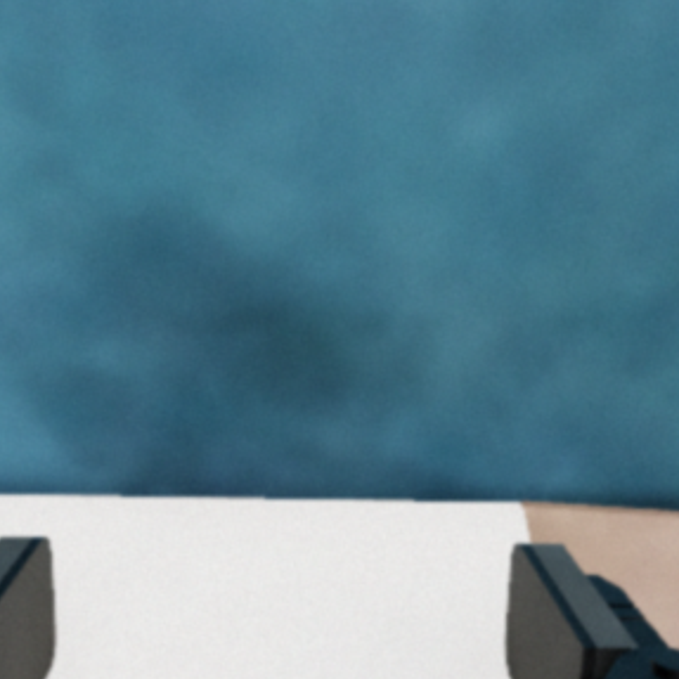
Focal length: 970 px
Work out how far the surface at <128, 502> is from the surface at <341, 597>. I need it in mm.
44mm
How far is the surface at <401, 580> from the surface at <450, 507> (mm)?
19mm
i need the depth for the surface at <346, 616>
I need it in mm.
161mm
